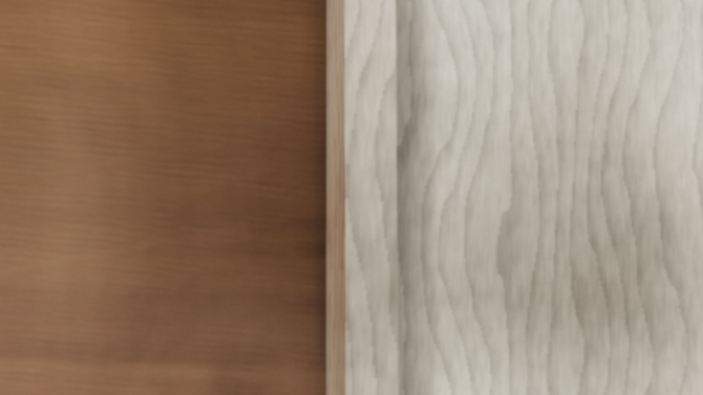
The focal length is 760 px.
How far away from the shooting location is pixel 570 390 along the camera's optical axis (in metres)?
0.153

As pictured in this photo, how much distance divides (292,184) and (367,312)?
0.047 m

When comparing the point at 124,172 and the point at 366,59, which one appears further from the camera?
the point at 124,172

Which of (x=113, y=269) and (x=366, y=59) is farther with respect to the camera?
(x=113, y=269)

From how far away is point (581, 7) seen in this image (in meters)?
0.161

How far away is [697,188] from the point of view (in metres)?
0.160

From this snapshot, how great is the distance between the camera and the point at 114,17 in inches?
6.10

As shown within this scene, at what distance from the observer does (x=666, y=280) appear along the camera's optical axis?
15.7cm

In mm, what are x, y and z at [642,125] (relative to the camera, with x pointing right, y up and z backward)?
(57, 14, -160)

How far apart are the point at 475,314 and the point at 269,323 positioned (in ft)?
0.134

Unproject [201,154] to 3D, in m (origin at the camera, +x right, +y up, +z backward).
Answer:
(-0.031, 0.009, -0.154)

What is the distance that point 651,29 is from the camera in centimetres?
16.2

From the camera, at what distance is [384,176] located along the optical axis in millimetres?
118

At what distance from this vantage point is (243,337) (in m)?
0.152

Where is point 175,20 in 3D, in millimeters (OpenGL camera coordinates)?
(-37, 37, -156)

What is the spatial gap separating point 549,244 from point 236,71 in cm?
7.2

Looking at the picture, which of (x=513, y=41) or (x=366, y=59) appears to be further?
(x=513, y=41)

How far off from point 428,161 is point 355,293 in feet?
0.154

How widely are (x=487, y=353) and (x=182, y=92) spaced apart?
0.081 m

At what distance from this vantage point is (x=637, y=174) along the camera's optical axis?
15.9cm

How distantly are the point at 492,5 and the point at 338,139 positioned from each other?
0.052m
